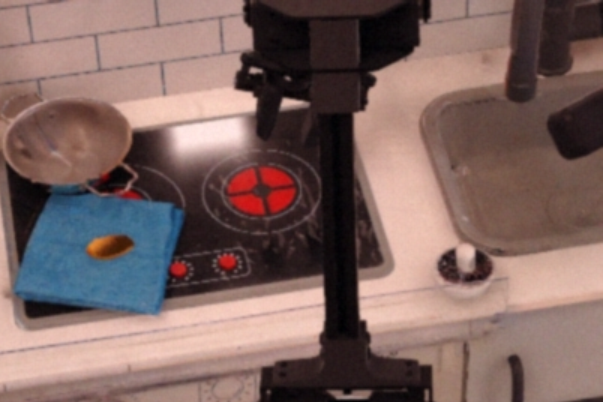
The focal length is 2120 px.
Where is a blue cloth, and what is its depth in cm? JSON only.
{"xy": [75, 282], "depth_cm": 155.3}
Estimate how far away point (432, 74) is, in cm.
171.2
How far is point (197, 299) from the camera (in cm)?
154.5
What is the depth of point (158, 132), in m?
1.673
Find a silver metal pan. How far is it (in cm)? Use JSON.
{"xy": [57, 155], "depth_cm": 165.9}
